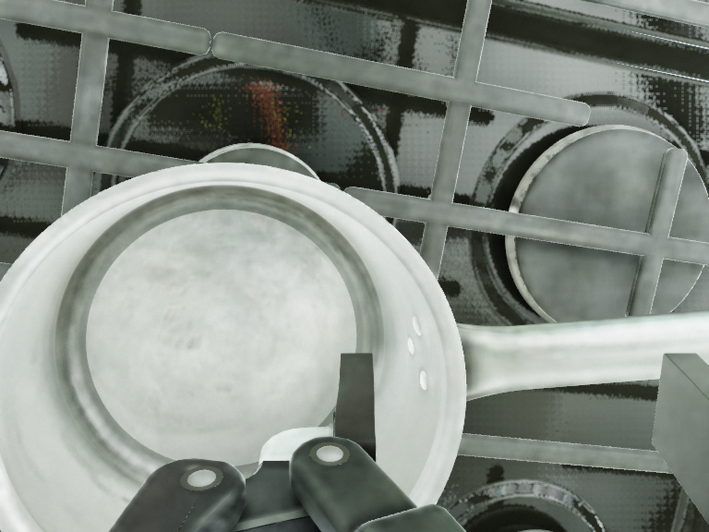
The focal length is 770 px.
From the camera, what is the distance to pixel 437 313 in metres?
0.250

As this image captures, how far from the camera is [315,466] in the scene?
0.367ft

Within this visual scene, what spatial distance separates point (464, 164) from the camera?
390 mm

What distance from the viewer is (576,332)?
0.255 m

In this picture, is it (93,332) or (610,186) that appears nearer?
(93,332)

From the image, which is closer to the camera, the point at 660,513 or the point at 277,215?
the point at 277,215

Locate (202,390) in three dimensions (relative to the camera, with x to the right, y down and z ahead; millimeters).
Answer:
(-63, 51, 320)

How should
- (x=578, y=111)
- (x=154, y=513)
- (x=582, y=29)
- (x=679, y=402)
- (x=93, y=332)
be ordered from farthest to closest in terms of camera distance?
(x=582, y=29)
(x=578, y=111)
(x=93, y=332)
(x=679, y=402)
(x=154, y=513)

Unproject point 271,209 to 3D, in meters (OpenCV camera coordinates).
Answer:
(-0.033, -0.023, 0.311)

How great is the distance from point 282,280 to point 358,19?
0.137 m

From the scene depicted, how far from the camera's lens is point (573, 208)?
375 mm

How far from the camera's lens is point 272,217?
0.312m

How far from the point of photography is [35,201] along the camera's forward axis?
1.175 feet

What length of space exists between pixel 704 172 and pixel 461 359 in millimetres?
236

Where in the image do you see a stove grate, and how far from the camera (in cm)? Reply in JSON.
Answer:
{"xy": [76, 152], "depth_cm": 29.9}

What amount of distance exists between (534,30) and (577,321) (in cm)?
17.7

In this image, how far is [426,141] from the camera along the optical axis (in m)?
0.385

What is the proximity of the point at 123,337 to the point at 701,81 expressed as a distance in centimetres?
31.6
